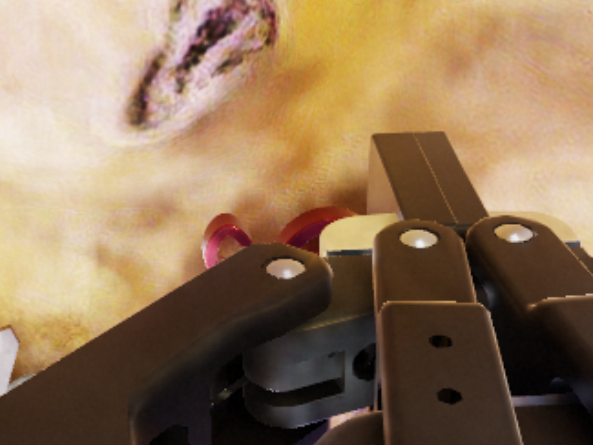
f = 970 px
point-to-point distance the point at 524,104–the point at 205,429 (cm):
9.7
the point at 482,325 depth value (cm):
10.2
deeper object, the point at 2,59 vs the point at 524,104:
point at 524,104
